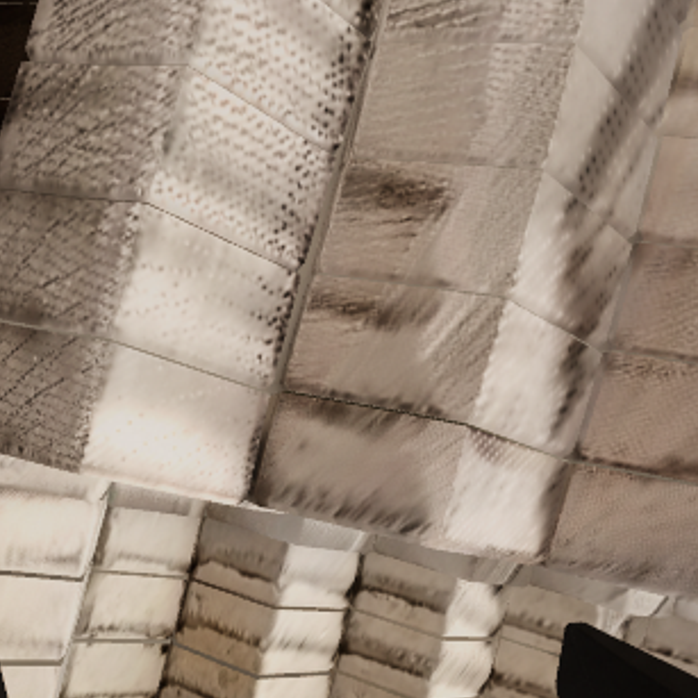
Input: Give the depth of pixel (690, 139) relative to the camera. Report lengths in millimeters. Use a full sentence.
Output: In camera coordinates, pixel (690, 139) has a depth of 500 millimeters.
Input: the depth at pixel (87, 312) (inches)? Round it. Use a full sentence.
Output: Pixel (87, 312) is at a depth of 14 inches.
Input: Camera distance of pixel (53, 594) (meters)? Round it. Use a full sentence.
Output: From where the picture was taken, pixel (53, 594) is about 0.55 meters away.
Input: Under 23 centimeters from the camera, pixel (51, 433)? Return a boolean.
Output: False
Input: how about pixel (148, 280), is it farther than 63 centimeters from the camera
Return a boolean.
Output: False
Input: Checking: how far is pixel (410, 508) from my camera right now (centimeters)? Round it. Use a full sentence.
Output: From where the picture was taken, pixel (410, 508) is about 39 centimeters away.
